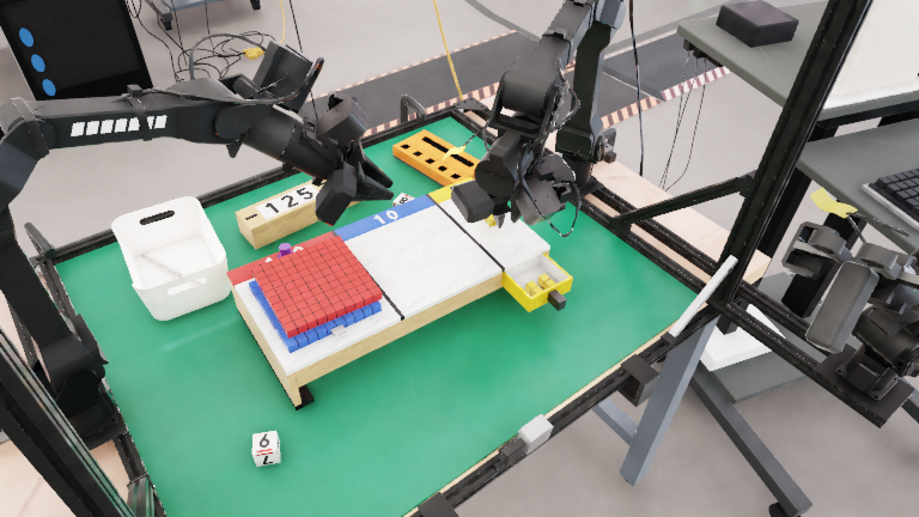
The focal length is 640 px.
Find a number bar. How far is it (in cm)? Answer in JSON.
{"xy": [309, 194], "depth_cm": 116.6}
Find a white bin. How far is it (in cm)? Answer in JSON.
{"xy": [189, 254], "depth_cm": 110.8}
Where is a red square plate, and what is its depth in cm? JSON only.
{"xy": [342, 287], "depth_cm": 90.1}
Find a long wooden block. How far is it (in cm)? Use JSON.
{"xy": [285, 225], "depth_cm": 113.7}
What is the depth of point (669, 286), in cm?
109.0
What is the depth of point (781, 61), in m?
1.391
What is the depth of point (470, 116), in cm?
148.3
